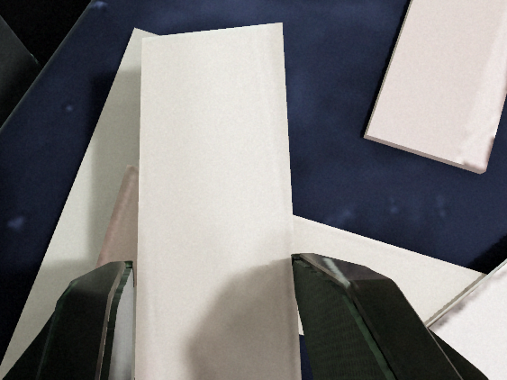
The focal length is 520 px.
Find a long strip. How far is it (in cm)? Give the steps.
Pixel: (221, 209)
Opposite edges: (137, 282), (293, 282)
Apparent span = 293 - 137 = 156 px
True span ≈ 3.1 cm
Distance from the camera = focal length * true span / apparent span = 520 * 3.1 / 156 = 10.3 cm
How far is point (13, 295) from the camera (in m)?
0.131
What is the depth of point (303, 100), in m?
0.146
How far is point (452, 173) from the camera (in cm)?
14.3
